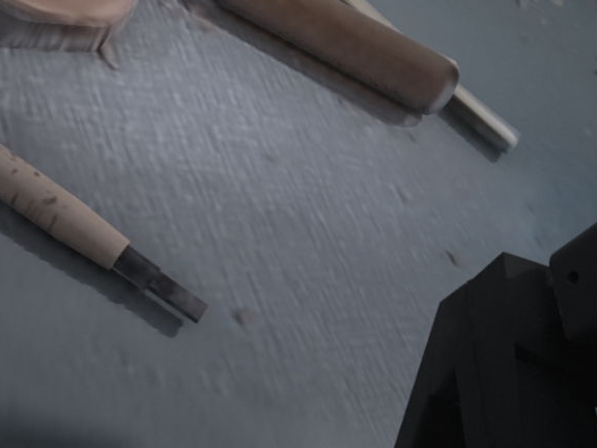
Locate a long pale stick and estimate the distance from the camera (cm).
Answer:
(503,141), 40.3 cm

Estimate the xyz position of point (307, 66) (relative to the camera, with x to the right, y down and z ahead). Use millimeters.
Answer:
(4, -72, 367)

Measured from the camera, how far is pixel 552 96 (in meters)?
0.495

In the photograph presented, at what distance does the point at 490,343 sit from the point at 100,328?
0.127 metres

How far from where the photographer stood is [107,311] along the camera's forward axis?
9.05 inches

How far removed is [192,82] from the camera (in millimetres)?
315

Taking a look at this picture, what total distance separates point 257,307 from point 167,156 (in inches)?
2.52

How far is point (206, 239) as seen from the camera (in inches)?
10.56

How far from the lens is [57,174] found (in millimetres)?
250

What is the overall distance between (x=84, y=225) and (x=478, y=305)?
128 millimetres

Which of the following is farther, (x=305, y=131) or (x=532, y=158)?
(x=532, y=158)

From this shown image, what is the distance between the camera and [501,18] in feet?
1.731

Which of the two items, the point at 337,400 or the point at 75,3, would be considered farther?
the point at 75,3

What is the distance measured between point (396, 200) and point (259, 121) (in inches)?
2.65

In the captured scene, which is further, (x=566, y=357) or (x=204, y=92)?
(x=204, y=92)

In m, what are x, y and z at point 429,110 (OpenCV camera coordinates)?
(0.062, -0.054, 0.382)

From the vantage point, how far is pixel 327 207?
0.313 metres

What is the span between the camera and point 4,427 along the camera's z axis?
7.63 inches
